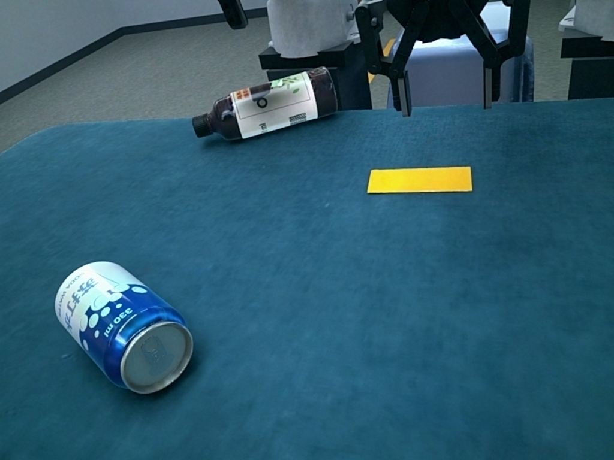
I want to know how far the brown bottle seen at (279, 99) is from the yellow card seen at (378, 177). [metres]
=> 0.199 m
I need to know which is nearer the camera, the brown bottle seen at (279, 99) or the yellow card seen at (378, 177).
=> the yellow card
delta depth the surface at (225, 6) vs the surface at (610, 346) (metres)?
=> 0.238 m
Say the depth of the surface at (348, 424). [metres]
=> 0.315 m
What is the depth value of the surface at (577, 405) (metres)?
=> 0.296 m
